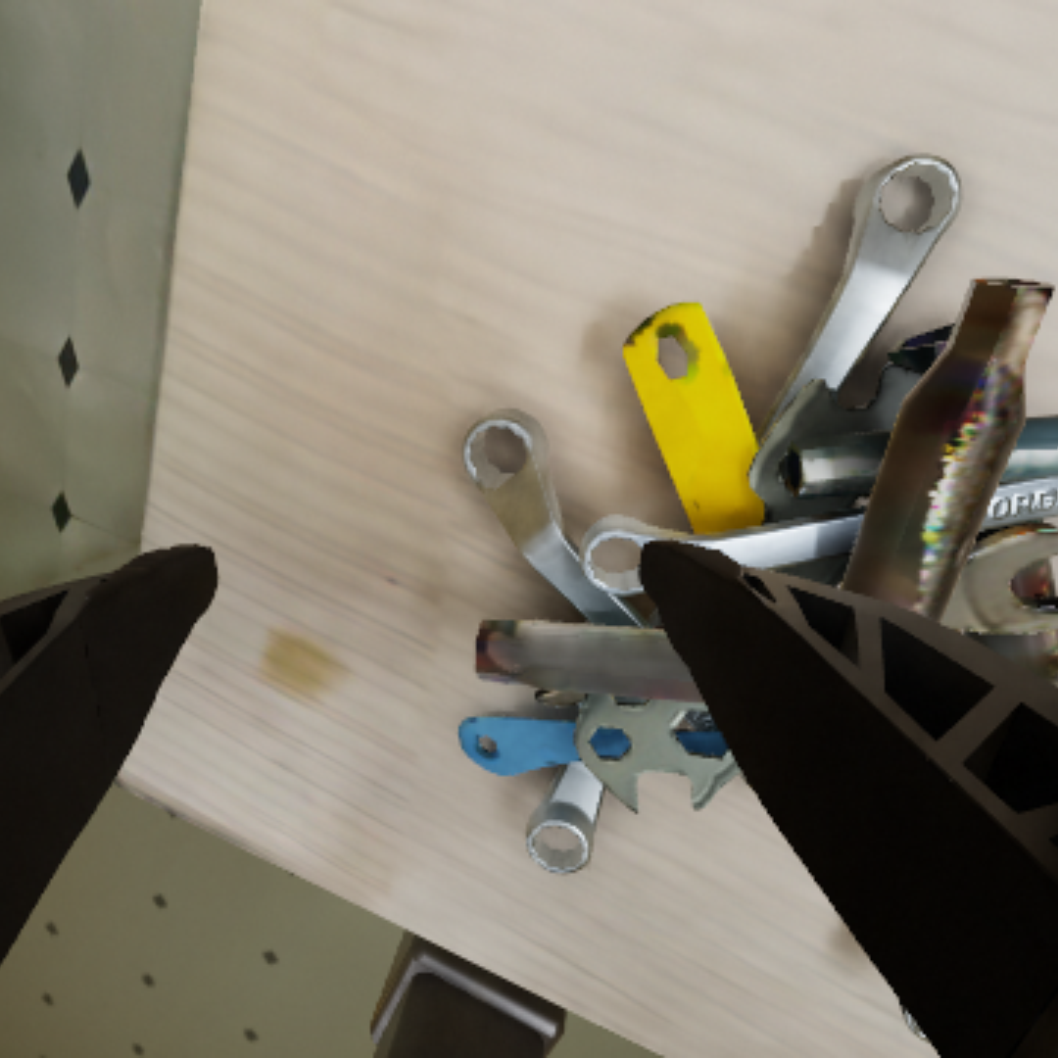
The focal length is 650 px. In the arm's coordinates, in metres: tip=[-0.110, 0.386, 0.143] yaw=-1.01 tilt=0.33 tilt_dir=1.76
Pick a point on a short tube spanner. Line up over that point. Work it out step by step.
Short tube spanner: at (618, 674)
Where the gripper would land: (513, 467)
Offset right in the image ~ 0.039 m
Offset up in the image ~ -0.043 m
Image right, in the arm's axes = (cos(yaw), sin(yaw)) = (cos(-1.01), sin(-1.01)) = (0.532, -0.847)
Image up, in the arm's axes = (-sin(yaw), cos(yaw)) = (0.847, 0.532)
Move = offset right * image right + offset up * image up = 0.039 * (0.532, -0.847) + (-0.043) * (0.847, 0.532) = (-0.016, -0.056) m
Target = tip + move = (-0.110, 0.386) + (-0.016, -0.056) = (-0.126, 0.330) m
Distance to move = sqrt((-0.016)**2 + (-0.056)**2) = 0.058 m
Lined up already (within 0.02 m)? 0.058 >= 0.02, so no
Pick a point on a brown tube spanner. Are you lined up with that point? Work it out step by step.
Brown tube spanner: at (985, 380)
Where the gripper would land: (513, 467)
Offset right in the image ~ 0.100 m
Offset up in the image ~ 0.035 m
Image right, in the arm's axes = (cos(yaw), sin(yaw)) = (cos(-1.01), sin(-1.01)) = (0.532, -0.847)
Image up, in the arm's axes = (-sin(yaw), cos(yaw)) = (0.847, 0.532)
Move = offset right * image right + offset up * image up = 0.100 * (0.532, -0.847) + 0.035 * (0.847, 0.532) = (0.083, -0.066) m
Target = tip + move = (-0.110, 0.386) + (0.083, -0.066) = (-0.027, 0.320) m
Distance to move = sqrt(0.083**2 + (-0.066)**2) = 0.106 m
Lined up (within 0.02 m)? 0.106 >= 0.02, so no
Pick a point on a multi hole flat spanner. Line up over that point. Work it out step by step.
Multi hole flat spanner: at (639, 727)
Where the gripper would land: (513, 467)
Offset right in the image ~ 0.047 m
Offset up in the image ~ -0.071 m
Image right, in the arm's axes = (cos(yaw), sin(yaw)) = (cos(-1.01), sin(-1.01)) = (0.532, -0.847)
Image up, in the arm's axes = (-sin(yaw), cos(yaw)) = (0.847, 0.532)
Move = offset right * image right + offset up * image up = 0.047 * (0.532, -0.847) + (-0.071) * (0.847, 0.532) = (-0.035, -0.078) m
Target = tip + move = (-0.110, 0.386) + (-0.035, -0.078) = (-0.145, 0.308) m
Distance to move = sqrt((-0.035)**2 + (-0.078)**2) = 0.085 m
Lined up already (within 0.02 m)? 0.085 >= 0.02, so no
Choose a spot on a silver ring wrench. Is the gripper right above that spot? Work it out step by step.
Silver ring wrench: at (871, 271)
Where the gripper would land: (513, 467)
Offset right in the image ~ 0.091 m
Offset up in the image ~ 0.058 m
Image right, in the arm's axes = (cos(yaw), sin(yaw)) = (cos(-1.01), sin(-1.01)) = (0.532, -0.847)
Image up, in the arm's axes = (-sin(yaw), cos(yaw)) = (0.847, 0.532)
Move = offset right * image right + offset up * image up = 0.091 * (0.532, -0.847) + 0.058 * (0.847, 0.532) = (0.098, -0.046) m
Target = tip + move = (-0.110, 0.386) + (0.098, -0.046) = (-0.012, 0.340) m
Distance to move = sqrt(0.098**2 + (-0.046)**2) = 0.108 m
Lined up (within 0.02 m)? 0.108 >= 0.02, so no
